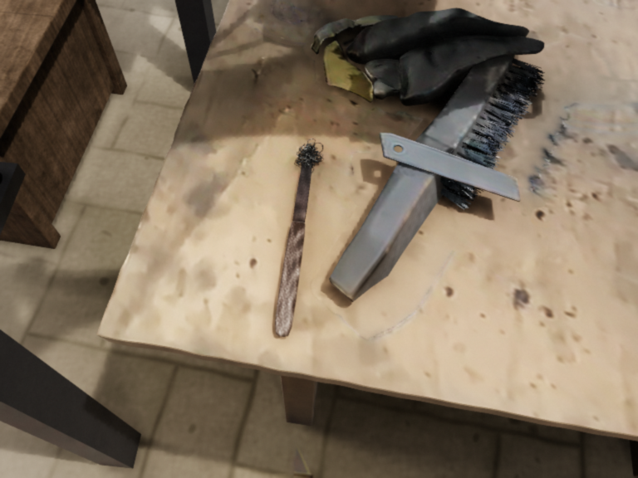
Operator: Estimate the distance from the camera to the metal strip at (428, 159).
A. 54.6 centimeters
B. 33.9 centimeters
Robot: B
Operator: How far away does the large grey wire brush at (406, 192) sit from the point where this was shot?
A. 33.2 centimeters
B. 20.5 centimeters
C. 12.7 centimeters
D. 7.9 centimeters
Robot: A
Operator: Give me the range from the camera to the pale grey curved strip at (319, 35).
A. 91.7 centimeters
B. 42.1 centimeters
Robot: B
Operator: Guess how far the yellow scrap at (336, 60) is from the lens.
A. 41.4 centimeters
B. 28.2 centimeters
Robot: A
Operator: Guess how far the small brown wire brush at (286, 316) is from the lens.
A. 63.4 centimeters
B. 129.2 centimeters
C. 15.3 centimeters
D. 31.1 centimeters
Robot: D
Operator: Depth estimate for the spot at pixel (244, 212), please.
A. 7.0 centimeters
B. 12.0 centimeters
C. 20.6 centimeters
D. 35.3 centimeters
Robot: D
